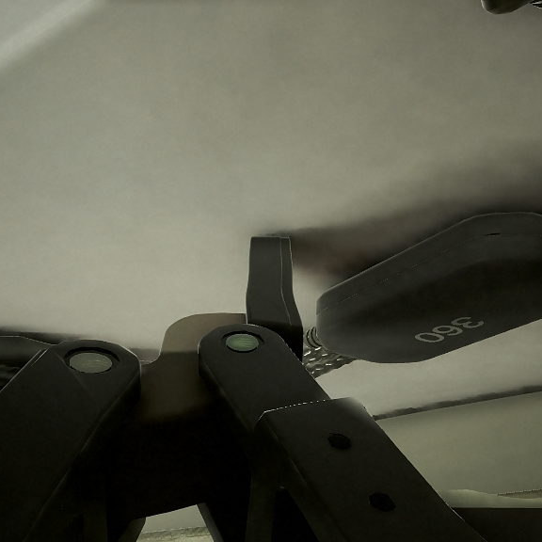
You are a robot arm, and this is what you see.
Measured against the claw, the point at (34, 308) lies left.
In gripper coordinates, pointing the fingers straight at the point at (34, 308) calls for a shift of 8.0 centimeters to the left and 1.2 centimeters down.
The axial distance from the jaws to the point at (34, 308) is 2.0 centimeters.
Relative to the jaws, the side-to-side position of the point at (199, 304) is 4.5 centimeters to the left.
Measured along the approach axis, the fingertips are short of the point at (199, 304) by 1.6 centimeters.
